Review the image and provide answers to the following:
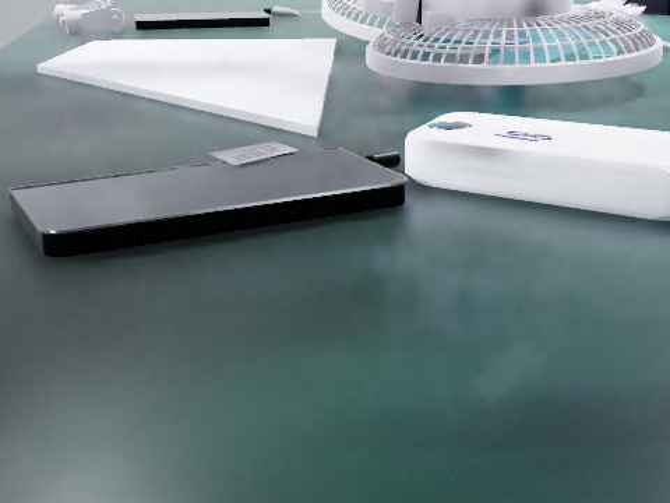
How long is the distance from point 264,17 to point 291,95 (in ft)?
1.72

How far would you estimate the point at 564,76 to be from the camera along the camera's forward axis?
2.011ft

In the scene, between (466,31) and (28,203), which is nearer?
(28,203)

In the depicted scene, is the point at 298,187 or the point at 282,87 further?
the point at 282,87

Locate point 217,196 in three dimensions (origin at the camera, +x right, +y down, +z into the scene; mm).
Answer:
(-49, -23, 389)

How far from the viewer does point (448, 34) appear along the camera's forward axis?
647 mm

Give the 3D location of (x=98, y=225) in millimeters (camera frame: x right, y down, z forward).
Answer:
(-88, -10, 350)

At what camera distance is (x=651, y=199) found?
381 millimetres

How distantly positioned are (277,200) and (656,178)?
0.15 m

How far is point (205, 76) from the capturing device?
28.64 inches

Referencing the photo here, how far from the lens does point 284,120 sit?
561 mm

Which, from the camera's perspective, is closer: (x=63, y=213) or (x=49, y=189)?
(x=63, y=213)

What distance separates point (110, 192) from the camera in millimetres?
397

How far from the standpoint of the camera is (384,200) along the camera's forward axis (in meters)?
0.40

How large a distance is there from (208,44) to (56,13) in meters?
0.34

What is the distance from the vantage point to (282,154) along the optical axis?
456 mm

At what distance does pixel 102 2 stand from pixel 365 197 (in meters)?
0.86
